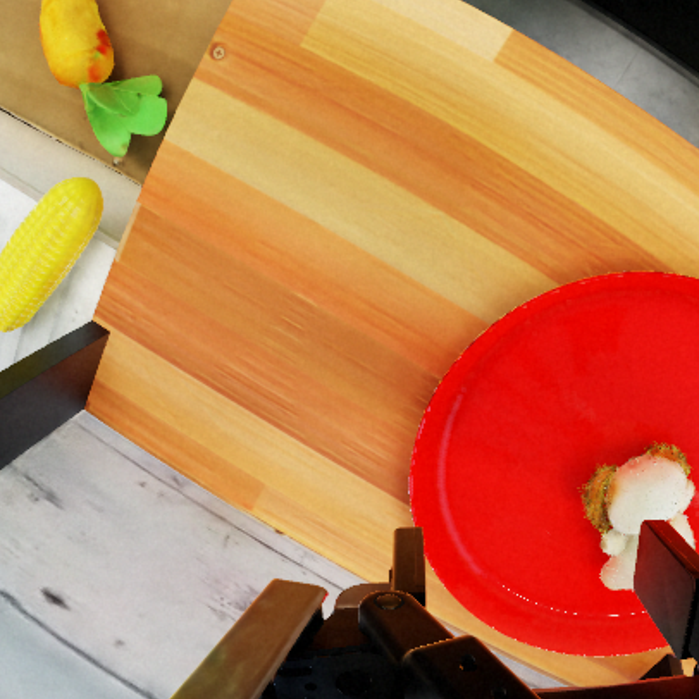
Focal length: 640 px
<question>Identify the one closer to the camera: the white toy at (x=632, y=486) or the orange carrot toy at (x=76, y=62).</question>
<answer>white toy</answer>
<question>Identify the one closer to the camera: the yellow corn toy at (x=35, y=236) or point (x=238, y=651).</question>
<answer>point (x=238, y=651)</answer>
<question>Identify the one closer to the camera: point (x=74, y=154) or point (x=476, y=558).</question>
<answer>point (x=476, y=558)</answer>
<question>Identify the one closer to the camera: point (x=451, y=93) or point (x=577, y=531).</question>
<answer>point (x=451, y=93)</answer>
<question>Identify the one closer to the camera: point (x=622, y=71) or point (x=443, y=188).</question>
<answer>point (x=443, y=188)</answer>
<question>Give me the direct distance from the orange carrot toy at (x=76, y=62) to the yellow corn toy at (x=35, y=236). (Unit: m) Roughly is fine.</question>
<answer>0.13</answer>
